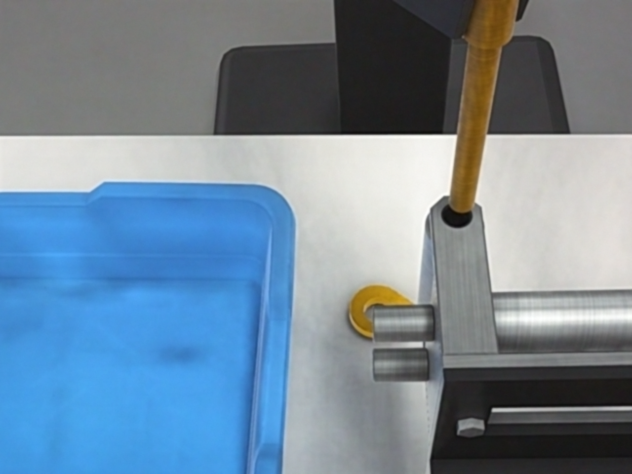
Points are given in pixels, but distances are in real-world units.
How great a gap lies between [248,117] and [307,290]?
83.6 cm

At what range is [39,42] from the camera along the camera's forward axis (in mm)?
1746

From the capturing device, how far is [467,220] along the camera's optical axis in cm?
33.8

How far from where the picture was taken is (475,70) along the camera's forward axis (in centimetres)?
25.5

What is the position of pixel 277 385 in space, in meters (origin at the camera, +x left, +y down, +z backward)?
(0.020, 0.076, -0.430)

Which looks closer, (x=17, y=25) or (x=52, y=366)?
(x=52, y=366)

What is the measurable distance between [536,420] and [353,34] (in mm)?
767

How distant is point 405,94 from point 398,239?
609 mm

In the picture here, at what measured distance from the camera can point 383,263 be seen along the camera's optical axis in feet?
1.787

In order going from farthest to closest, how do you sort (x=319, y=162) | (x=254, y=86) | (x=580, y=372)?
(x=254, y=86) → (x=319, y=162) → (x=580, y=372)

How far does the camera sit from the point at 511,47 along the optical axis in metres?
1.384

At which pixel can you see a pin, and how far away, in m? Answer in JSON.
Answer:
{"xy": [482, 56], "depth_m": 0.249}

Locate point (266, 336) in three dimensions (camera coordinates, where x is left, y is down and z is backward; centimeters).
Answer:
(2.6, 5.4, -44.9)

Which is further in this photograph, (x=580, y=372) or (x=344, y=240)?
(x=344, y=240)

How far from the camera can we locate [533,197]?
1.858ft

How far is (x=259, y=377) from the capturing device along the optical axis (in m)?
0.445

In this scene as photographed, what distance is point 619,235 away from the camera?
546 mm

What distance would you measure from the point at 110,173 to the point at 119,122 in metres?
1.057
